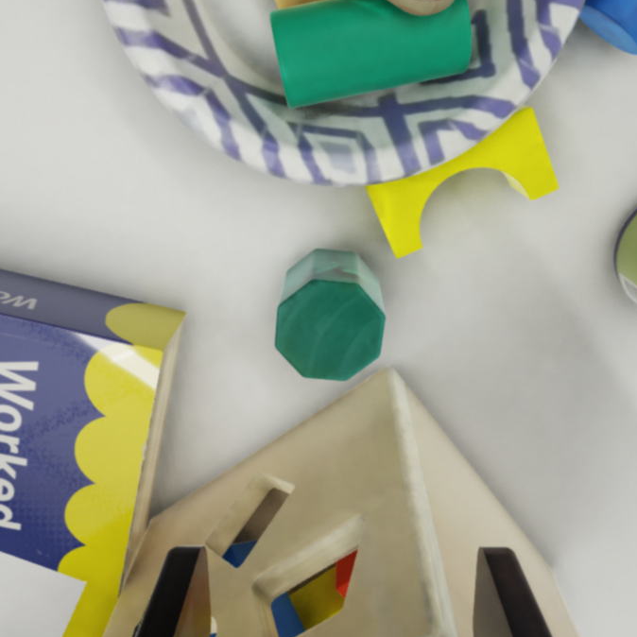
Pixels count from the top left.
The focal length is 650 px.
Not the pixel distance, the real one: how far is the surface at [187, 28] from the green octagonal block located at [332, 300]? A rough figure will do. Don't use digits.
Ten centimetres

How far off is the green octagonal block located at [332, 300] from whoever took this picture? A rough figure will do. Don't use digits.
Twenty-two centimetres

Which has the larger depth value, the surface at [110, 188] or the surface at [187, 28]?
The surface at [110, 188]

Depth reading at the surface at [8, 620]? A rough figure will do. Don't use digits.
Twenty-eight centimetres

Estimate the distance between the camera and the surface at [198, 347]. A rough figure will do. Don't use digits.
Twenty-eight centimetres

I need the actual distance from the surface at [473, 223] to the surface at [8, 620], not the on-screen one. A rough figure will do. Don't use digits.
Twenty-five centimetres

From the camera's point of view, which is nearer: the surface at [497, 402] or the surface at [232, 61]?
The surface at [232, 61]

